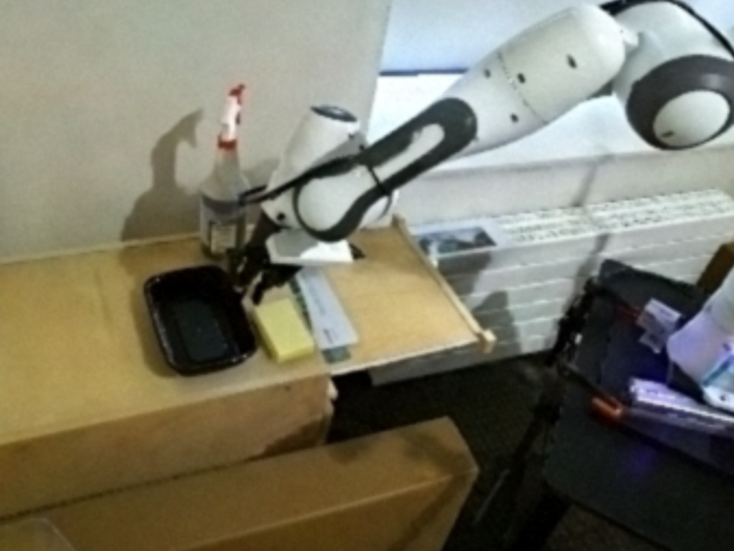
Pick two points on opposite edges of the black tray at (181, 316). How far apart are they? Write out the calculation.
Physical span ≈ 15.2 cm
Edges: (155, 334), (243, 304)
Apparent span = √((243 - 155)² + (334 - 304)²) = 93 px
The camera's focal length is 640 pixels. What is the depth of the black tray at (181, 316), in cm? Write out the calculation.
Distance = focal length × physical span / apparent span = 640 × 15.2 / 93 = 104.6 cm
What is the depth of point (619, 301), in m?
1.175
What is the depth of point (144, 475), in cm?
102.5
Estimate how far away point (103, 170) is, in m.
1.219
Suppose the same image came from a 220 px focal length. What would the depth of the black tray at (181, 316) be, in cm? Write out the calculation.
Distance = focal length × physical span / apparent span = 220 × 15.2 / 93 = 36.0 cm
